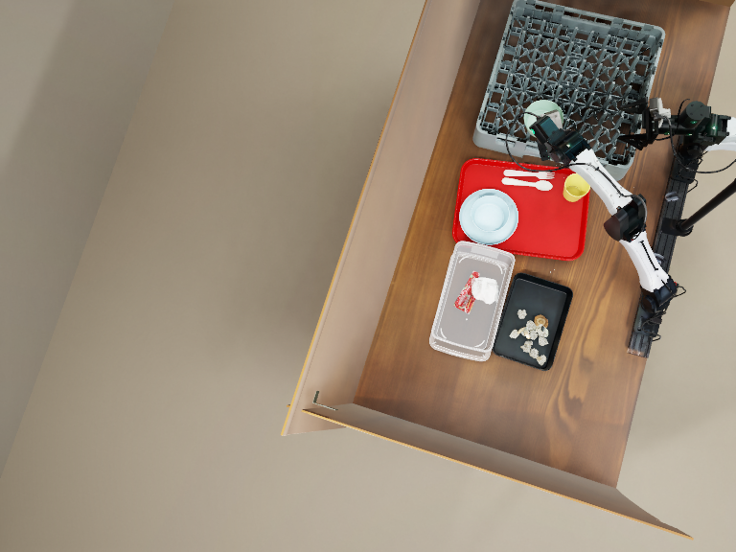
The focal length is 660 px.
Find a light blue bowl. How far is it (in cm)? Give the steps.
Location: (488, 211)
Opposite edges: (470, 213), (509, 213)
Apparent size = 509 - 470 = 39 px
Actual size ≈ 12.1 cm
Depth = focal length * actual size / apparent size = 660 * 12.1 / 39 = 204.8 cm
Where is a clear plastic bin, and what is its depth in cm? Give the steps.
Location: (454, 326)
Opposite edges: (460, 346), (486, 245)
Apparent size = sqrt((486 - 460)^2 + (346 - 245)^2) = 104 px
Actual size ≈ 32.4 cm
Depth = focal length * actual size / apparent size = 660 * 32.4 / 104 = 205.6 cm
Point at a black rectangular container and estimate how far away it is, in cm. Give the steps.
Location: (551, 301)
Opposite edges: (519, 363), (545, 280)
Apparent size = sqrt((545 - 519)^2 + (363 - 280)^2) = 87 px
Actual size ≈ 26.8 cm
Depth = focal length * actual size / apparent size = 660 * 26.8 / 87 = 203.3 cm
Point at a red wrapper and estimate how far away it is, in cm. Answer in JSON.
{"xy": [475, 274], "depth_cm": 207.8}
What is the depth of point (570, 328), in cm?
203.7
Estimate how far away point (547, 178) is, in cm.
212.8
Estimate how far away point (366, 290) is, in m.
1.718
